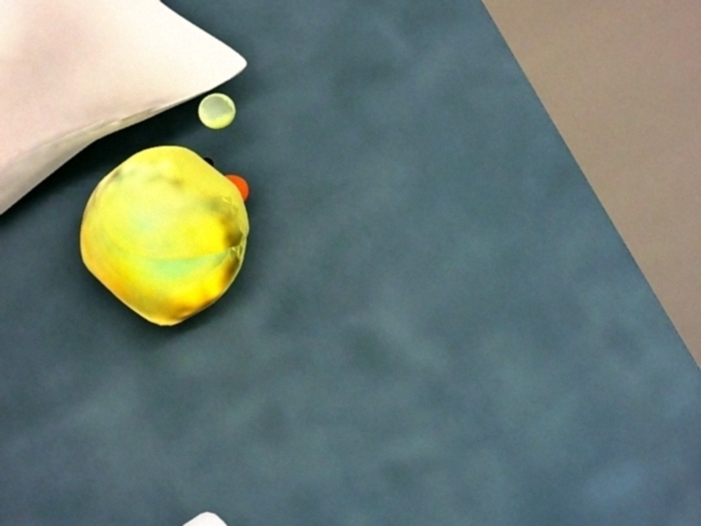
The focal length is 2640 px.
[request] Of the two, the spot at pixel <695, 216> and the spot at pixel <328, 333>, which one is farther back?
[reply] spot at pixel <695, 216>
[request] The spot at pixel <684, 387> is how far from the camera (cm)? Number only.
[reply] 56.3
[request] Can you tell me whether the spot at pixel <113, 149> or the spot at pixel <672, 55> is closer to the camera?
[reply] spot at pixel <113, 149>
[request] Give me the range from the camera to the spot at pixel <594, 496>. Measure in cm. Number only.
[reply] 55.4
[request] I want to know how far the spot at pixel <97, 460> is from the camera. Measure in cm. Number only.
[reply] 56.4
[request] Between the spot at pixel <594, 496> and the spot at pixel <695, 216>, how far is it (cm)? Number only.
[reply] 85.2
